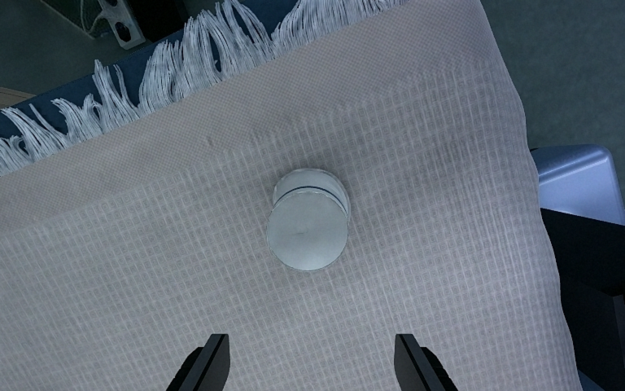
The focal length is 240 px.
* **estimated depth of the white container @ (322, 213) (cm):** 14.2
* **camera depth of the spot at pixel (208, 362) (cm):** 9.3
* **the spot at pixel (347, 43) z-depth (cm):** 20.5
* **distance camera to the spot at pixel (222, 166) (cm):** 22.3
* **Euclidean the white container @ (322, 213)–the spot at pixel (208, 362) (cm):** 8.7
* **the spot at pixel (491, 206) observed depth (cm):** 22.3
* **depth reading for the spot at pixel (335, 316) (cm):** 24.3
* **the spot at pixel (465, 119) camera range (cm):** 21.2
